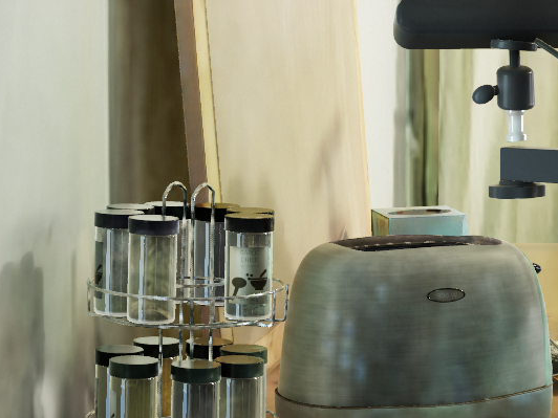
range to the wire rack seen at [189, 326] ... 175 centimeters
the spot at [505, 144] depth value ... 395 centimeters
sensor-to-spot at [301, 311] distance ... 194 centimeters
range to the spot at [231, 145] ... 217 centimeters
